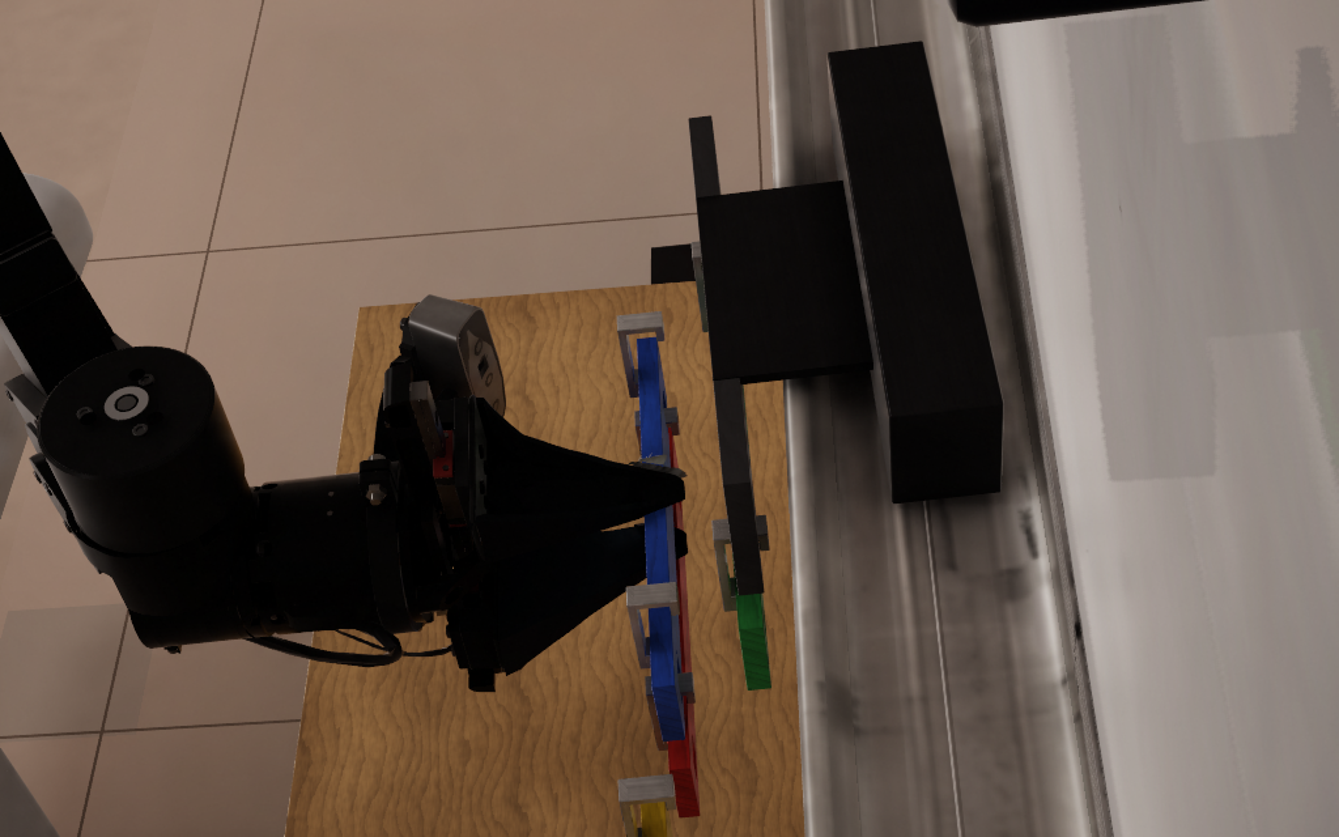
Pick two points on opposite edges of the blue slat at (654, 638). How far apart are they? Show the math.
True size ≈ 8.0 cm
Endpoints: (646, 515), (662, 738)
Apparent size = √((662 − 646)² + (738 − 515)²) = 224 px
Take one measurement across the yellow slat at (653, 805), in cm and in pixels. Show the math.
True size ≈ 1.7 cm
Endpoints: (619, 805), (676, 805)
Apparent size = 676 − 619 = 57 px
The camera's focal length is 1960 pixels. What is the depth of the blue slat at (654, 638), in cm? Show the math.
Depth = focal length × true size ÷ apparent size = 1960 × 8.0 ÷ 224 = 70.0 cm
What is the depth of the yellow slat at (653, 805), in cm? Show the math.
Depth = focal length × true size ÷ apparent size = 1960 × 1.7 ÷ 57 = 58.5 cm
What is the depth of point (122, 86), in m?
2.319
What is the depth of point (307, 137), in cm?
222.1
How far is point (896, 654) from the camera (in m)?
0.537
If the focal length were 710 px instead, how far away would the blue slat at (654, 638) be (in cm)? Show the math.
Depth = focal length × true size ÷ apparent size = 710 × 8.0 ÷ 224 = 25.4 cm
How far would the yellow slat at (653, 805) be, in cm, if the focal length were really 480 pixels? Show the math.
Depth = focal length × true size ÷ apparent size = 480 × 1.7 ÷ 57 = 14.3 cm
